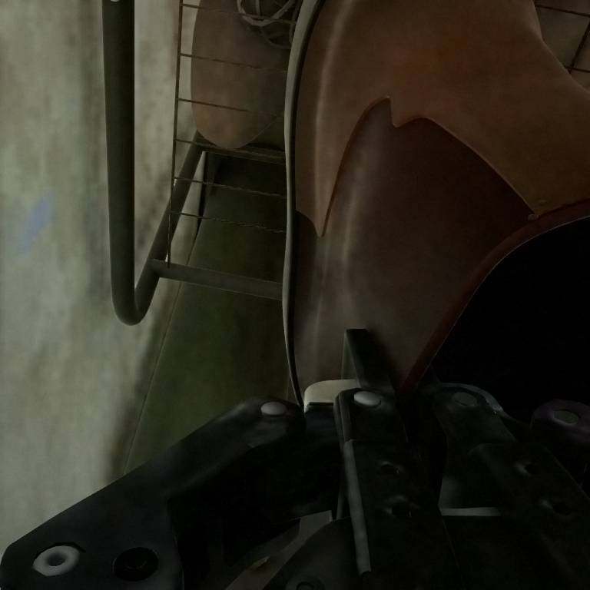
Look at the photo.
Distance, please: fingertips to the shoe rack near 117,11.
19.2 centimeters

